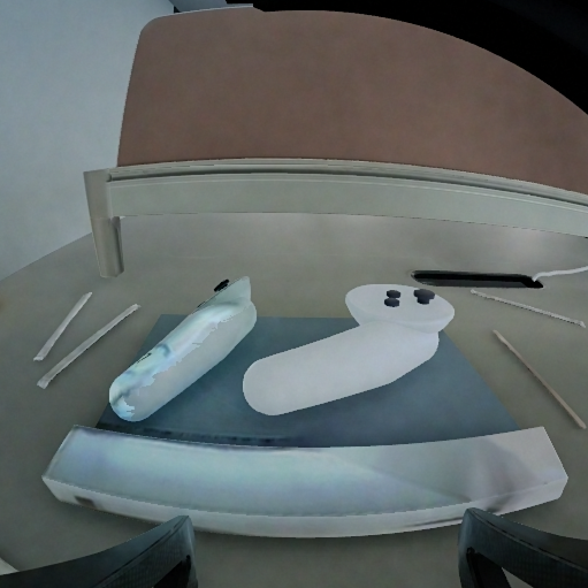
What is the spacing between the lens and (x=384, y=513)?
0.379 feet

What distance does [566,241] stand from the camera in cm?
72.2

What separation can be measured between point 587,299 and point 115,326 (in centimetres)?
57.2

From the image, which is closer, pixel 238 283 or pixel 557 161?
pixel 238 283

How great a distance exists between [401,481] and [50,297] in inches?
16.36

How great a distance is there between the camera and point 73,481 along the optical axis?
0.390ft

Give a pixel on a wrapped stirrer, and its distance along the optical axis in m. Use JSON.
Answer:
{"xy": [60, 366], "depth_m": 0.230}

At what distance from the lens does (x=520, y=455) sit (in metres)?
0.13

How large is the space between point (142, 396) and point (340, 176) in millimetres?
294

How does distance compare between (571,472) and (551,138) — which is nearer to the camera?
(571,472)

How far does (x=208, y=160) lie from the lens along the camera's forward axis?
35.8 centimetres

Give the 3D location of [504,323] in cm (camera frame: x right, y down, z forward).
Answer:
(21.0, 3.0, 31.0)

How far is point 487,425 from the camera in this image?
0.17 m

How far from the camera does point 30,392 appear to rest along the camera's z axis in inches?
7.91

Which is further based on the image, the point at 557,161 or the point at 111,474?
the point at 557,161

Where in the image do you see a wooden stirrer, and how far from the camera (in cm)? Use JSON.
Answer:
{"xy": [578, 419], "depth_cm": 17.3}

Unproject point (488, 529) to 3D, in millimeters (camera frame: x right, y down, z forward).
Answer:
(47, 57, 63)

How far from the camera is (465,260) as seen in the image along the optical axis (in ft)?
1.66

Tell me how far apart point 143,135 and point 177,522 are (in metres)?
0.40
